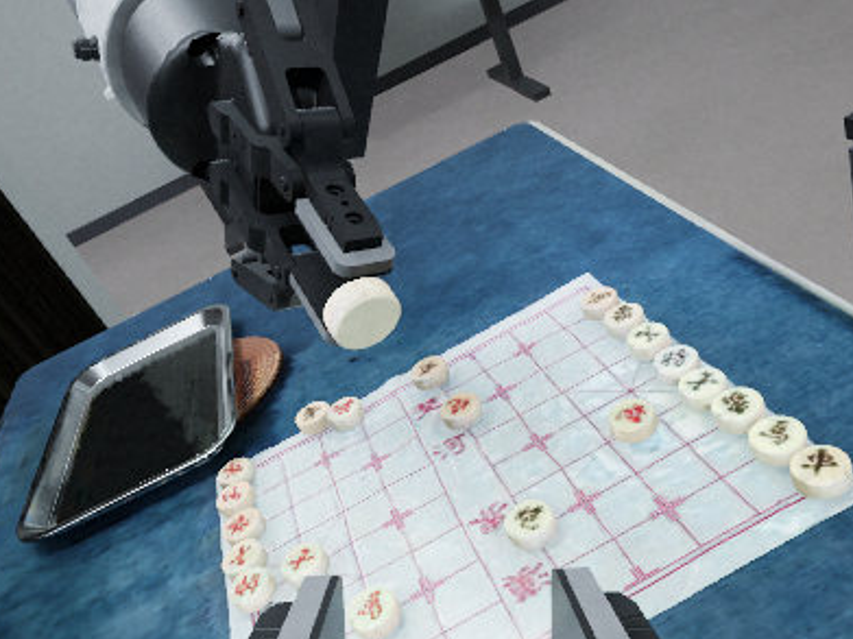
Question: is the gripper right of the spot at pixel (782,537)
Answer: Nope

Question: Tell the distance of the fingers tips to the spot at pixel (409,474). Roughly is fine.
Answer: 31 centimeters

Question: how much further forward from the gripper tips to the spot at pixel (782,537)
Roughly is fine.
Answer: 18 centimeters

